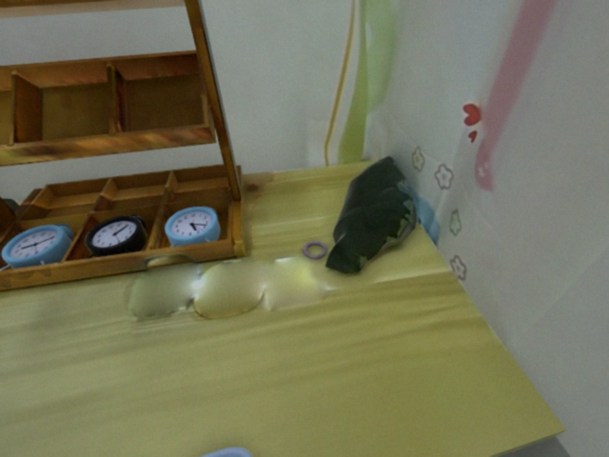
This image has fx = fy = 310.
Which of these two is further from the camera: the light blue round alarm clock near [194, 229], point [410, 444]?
the light blue round alarm clock near [194, 229]
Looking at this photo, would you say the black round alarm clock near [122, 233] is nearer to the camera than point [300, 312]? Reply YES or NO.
NO
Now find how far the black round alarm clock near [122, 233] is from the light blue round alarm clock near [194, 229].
12.3 cm
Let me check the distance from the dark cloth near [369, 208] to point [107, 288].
43.7 cm
